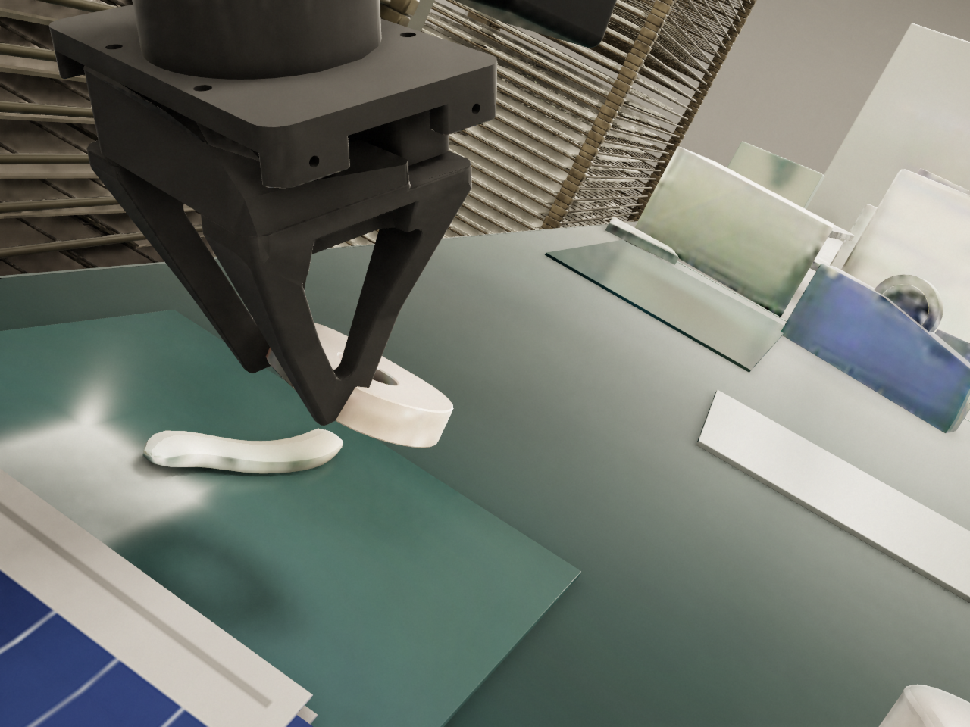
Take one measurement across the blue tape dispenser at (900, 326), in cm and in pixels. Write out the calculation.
Physical span ≈ 14.6 cm
Opposite edges: (865, 385), (928, 281)
Span in pixels = √((928 − 865)² + (385 − 281)²) = 122 px
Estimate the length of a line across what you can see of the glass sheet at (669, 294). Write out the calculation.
Physical span ≈ 24.4 cm
Opposite edges: (582, 246), (769, 350)
Span in pixels = √((769 − 582)² + (350 − 246)²) = 214 px
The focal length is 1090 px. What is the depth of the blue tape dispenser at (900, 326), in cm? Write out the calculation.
Distance = focal length × physical span ÷ span in pixels = 1090 × 14.6 ÷ 122 = 130.4 cm
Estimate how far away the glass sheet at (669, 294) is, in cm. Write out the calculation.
Distance = focal length × physical span ÷ span in pixels = 1090 × 24.4 ÷ 214 = 124.3 cm
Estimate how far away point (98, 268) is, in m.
0.536
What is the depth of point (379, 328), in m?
0.294
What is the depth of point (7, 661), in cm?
25.1
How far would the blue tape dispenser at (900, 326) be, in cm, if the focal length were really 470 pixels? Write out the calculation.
Distance = focal length × physical span ÷ span in pixels = 470 × 14.6 ÷ 122 = 56.2 cm
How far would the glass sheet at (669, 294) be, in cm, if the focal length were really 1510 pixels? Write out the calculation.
Distance = focal length × physical span ÷ span in pixels = 1510 × 24.4 ÷ 214 = 172.2 cm
